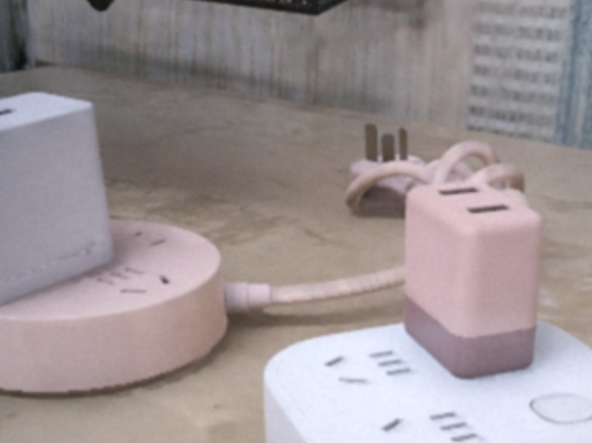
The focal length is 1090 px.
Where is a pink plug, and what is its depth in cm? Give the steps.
Location: (453, 306)
Edges: (471, 378), (474, 181)
Size in pixels = sqrt((474 - 471)^2 + (378 - 181)^2) = 197 px
True size: about 5.8 cm
Depth = focal length * true size / size in pixels = 1090 * 5.8 / 197 = 32.1 cm
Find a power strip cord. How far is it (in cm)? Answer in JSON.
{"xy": [385, 279], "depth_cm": 41.2}
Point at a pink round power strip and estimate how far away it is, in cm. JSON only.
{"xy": [146, 289], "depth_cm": 36.0}
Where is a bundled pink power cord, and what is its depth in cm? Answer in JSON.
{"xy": [383, 183], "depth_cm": 52.5}
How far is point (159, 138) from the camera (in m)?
0.668
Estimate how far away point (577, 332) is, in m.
0.415
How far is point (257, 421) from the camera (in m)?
0.343
